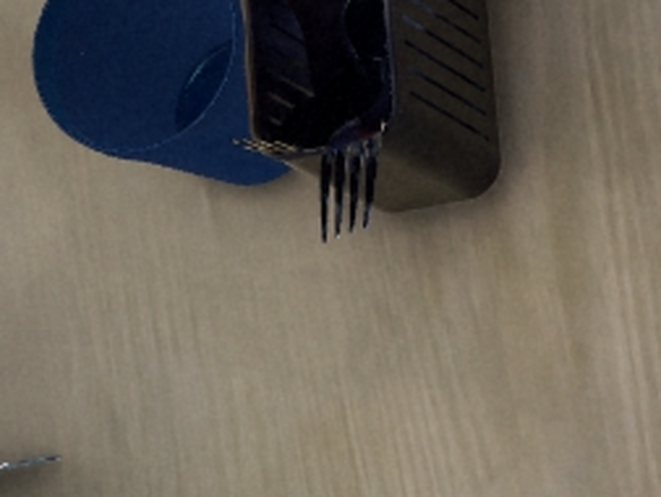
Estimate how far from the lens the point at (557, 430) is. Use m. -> That's 1.88m.
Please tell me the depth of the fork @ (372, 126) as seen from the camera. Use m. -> Approximately 1.81m.
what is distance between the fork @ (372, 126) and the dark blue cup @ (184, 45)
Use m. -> I'd say 0.16m.
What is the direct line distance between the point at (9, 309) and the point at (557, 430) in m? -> Around 0.25m.
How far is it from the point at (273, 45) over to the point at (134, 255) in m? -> 0.14m
